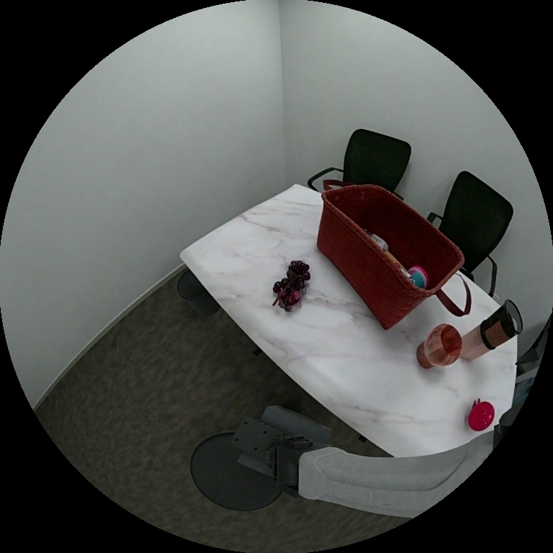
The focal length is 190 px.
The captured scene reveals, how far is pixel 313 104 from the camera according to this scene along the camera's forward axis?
1.05 metres

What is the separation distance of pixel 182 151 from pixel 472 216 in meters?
1.85

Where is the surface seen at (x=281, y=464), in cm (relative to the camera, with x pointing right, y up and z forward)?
(0.7, -23.6, 15.9)

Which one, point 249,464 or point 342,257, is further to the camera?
point 342,257

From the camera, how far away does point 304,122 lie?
1226 mm

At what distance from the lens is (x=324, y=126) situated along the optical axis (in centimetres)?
114.2

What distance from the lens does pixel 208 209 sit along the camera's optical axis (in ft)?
4.59

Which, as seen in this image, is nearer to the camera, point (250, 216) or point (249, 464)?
point (249, 464)

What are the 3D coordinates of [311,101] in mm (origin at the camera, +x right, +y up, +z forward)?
(273, 1370, 1035)

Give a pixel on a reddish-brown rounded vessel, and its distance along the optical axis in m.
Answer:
(439,338), 0.280 m

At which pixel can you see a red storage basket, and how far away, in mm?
(367,281), 404 mm

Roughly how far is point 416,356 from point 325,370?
238 millimetres

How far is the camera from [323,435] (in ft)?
0.90

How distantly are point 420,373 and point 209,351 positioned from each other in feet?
3.62

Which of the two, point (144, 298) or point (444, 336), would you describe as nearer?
point (444, 336)

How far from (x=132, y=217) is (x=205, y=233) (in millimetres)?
648

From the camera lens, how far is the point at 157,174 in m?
0.93

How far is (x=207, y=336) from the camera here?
114.9cm

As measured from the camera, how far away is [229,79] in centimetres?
78.4

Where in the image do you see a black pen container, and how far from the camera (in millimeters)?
[487, 325], 241 millimeters
